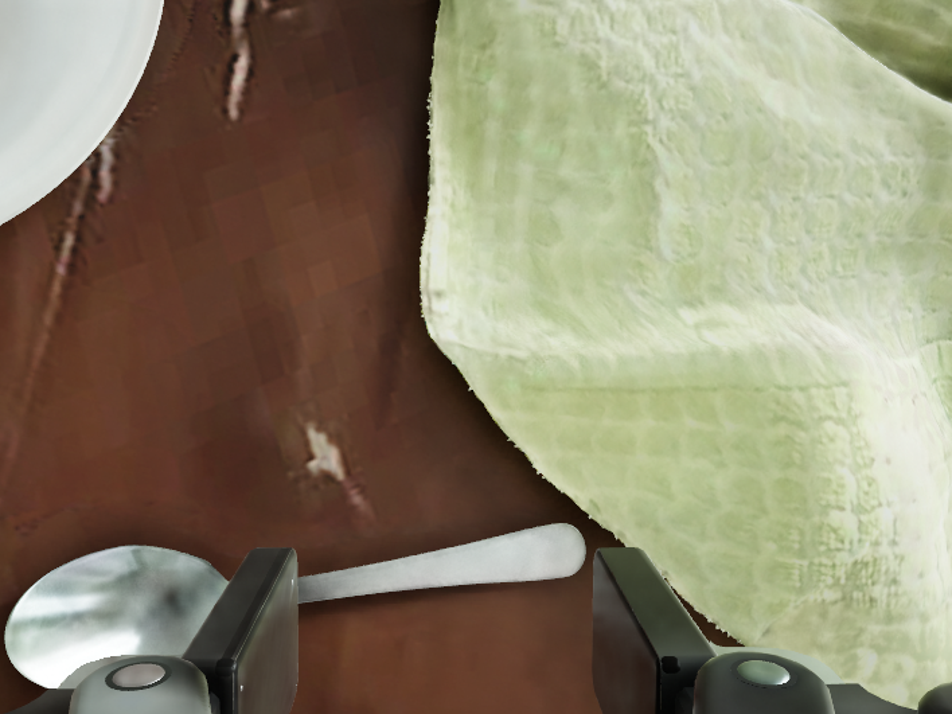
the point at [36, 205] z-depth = 217 millimetres.
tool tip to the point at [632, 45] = 153 millimetres.
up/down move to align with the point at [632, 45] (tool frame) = Up: 97 millimetres.
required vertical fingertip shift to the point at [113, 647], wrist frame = Down: 36 millimetres.
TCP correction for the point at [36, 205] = Left: 93 millimetres; up: 60 millimetres.
